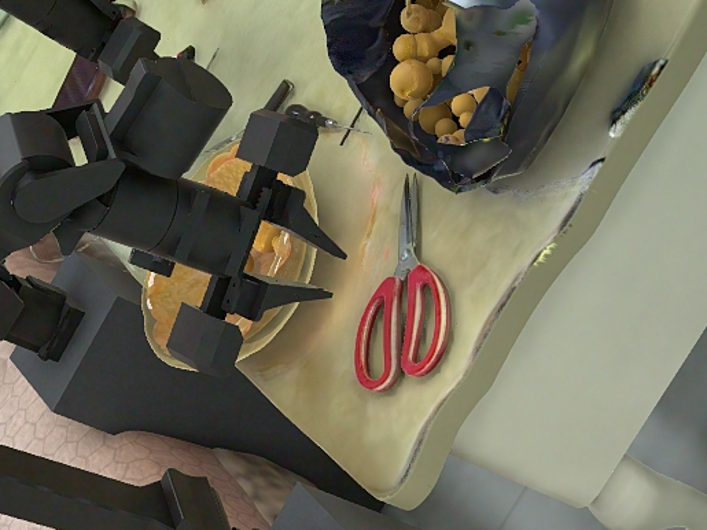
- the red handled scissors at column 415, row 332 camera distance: 160 centimeters
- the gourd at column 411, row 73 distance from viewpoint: 164 centimeters
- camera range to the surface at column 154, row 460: 202 centimeters
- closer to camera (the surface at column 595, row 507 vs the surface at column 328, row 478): The surface at column 595, row 507
